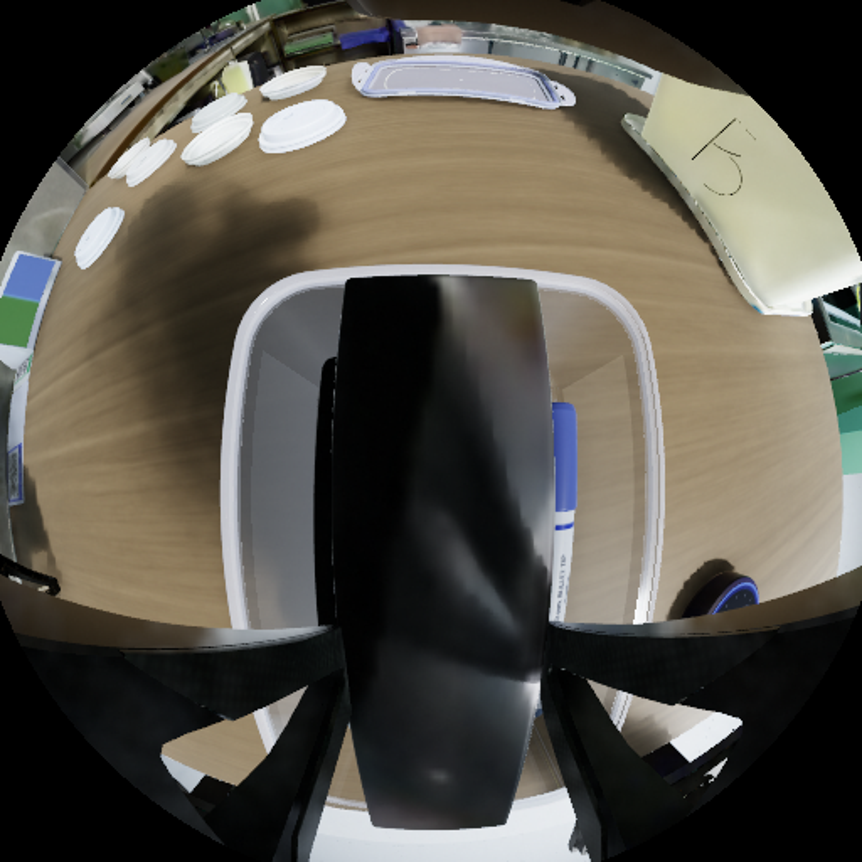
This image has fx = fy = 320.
Euclidean distance, fingertips → the white cup lid at x=290, y=137 in centimetres? Tell me briefly. Looks like 32.9 centimeters.
